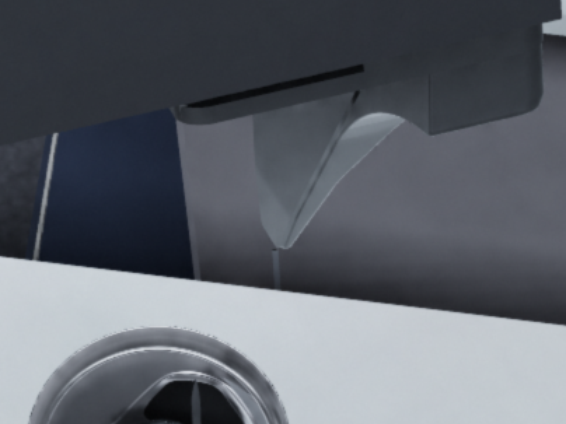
The estimated depth of the surface at [184, 266] from the camera is 54.1 in.
The range from the camera to the surface at [97, 413] is 19.2 in.
The distance from the camera to the surface at [42, 17] is 11.4 in.
From the surface at [363, 206] to the surface at [184, 266] it is 11.4 in.
The real-world distance between the surface at [42, 17] and the surface at [556, 302] is approximately 35.1 in.
In terms of distance to the camera, between the surface at [363, 206] and the surface at [531, 100] the larger belongs to the surface at [363, 206].
In the real scene, the surface at [457, 45] and the surface at [531, 100] are separated by 0.7 in, point to point.
As for the surface at [457, 45] and the surface at [556, 302], the farther away is the surface at [556, 302].
